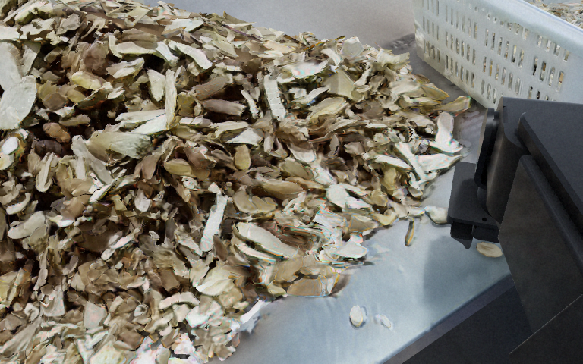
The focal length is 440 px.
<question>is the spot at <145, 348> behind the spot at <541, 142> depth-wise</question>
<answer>yes</answer>
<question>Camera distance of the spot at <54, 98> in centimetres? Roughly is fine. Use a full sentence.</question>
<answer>Seen from the camera, the spot at <54, 98> lies at a depth of 44 centimeters.</answer>
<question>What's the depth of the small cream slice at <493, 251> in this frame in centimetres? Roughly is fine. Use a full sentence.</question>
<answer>Along the camera's viewing axis, the small cream slice at <493, 251> is 48 centimeters out.</answer>
